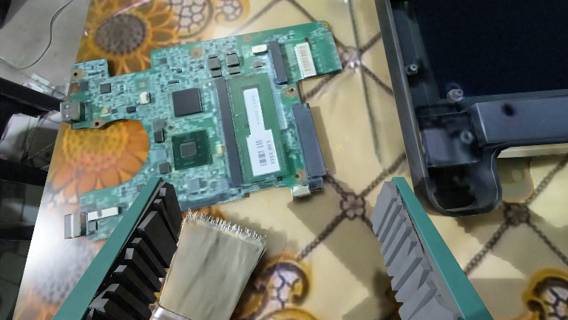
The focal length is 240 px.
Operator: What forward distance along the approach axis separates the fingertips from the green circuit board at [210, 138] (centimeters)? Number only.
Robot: 6.2
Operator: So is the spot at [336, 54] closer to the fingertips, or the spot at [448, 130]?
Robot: spot at [448, 130]
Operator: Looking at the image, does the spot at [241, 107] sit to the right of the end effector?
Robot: no
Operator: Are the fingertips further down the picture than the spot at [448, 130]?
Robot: yes
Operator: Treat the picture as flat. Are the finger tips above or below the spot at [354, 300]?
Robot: above
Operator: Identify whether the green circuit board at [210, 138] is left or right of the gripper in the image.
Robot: left
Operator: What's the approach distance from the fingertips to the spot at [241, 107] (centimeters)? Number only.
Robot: 7.5
